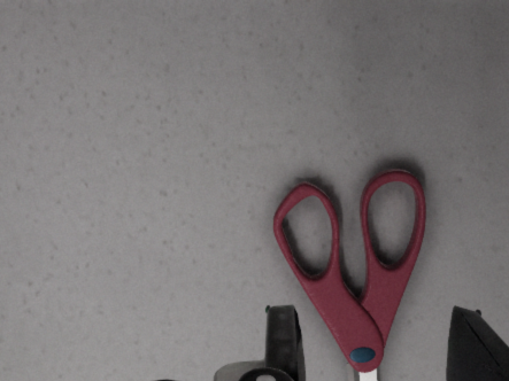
how to center the jaws on the spot at 160,172? left or right, up or down, how much
1) right 79 millimetres, then down 28 millimetres
2) left 79 millimetres, then down 28 millimetres
3) left 79 millimetres, then up 28 millimetres
4) right 79 millimetres, then up 28 millimetres
3)
What's the sideways correction so the jaws line up with the spot at 56,210?
1) left 129 millimetres
2) right 129 millimetres
1)
Please report the distance between the fingertips and the scissors at 359,320.
1) 157 millimetres
2) 110 millimetres
2)
Advance the TCP 80 millimetres along its approach direction: would it remain short of the spot at 160,172?
1) No
2) Yes
2)
In the gripper's frame of reference, is the spot at 56,210 up or down from the jaws' axis, and how much?
Up 9 millimetres
I need the approach-axis distance from the fingertips to the spot at 56,210.
1) 110 millimetres
2) 54 millimetres
3) 26 millimetres
1)
